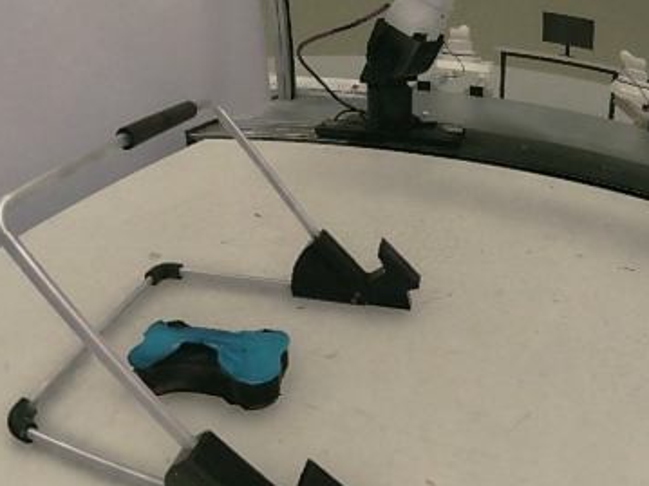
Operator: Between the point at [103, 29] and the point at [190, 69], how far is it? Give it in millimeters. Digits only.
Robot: 191
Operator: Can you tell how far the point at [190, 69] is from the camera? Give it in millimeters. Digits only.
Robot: 692
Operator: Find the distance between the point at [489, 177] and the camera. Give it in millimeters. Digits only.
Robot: 471
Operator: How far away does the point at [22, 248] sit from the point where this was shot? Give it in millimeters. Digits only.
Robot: 112
